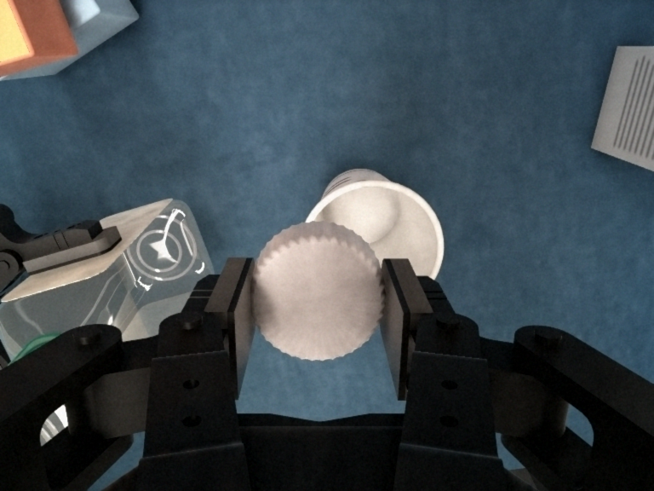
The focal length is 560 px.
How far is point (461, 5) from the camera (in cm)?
33.5
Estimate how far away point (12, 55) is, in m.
0.232
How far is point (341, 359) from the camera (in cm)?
41.4
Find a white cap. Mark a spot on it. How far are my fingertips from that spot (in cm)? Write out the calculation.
Where the fingertips would meet: pixel (318, 299), depth ≈ 15.4 cm
White cap: pixel (309, 299), depth ≈ 14.7 cm
Ahead = object depth - fingertip depth = 14.7 - 15.4 = -0.7 cm
Right of the fingertips ≈ -0.2 cm
Down from the fingertips ≈ 0.0 cm
Total distance = √(ahead² + right² + down²) = √((-0.7)² + (-0.2)² + 0.0²) = 0.7 cm
